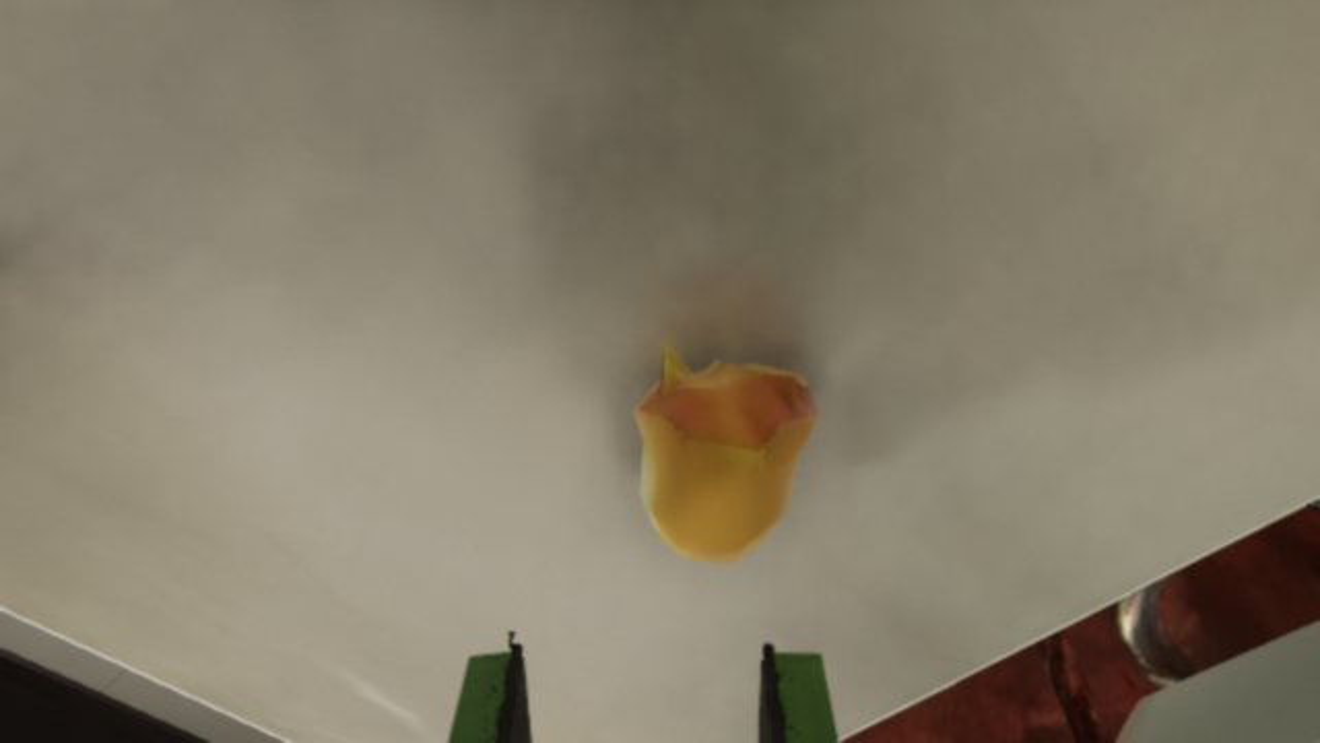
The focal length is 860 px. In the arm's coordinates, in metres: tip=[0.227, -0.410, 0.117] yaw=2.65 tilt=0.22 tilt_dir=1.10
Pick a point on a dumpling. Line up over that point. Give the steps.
Dumpling: at (720, 417)
Going straight down, the gripper lands at: (648, 467)
Error right in the image ≈ 0.012 m
Error up in the image ≈ 0.028 m
Image right, in the arm's axes = (cos(yaw), sin(yaw)) = (cos(2.65), sin(2.65)) = (-0.882, 0.472)
Image up, in the arm's axes = (-sin(yaw), cos(yaw)) = (-0.472, -0.882)
Move = error right * image right + error up * image up = 0.012 * (-0.882, 0.472) + 0.028 * (-0.472, -0.882) = (-0.024, -0.019) m
Goal = tip + move = (0.227, -0.410) + (-0.024, -0.019) = (0.203, -0.429) m
Distance to move = sqrt((-0.024)^2 + (-0.019)^2) = 0.031 m
Already lined up (within 0.02 m)? 0.031 >= 0.02, so no
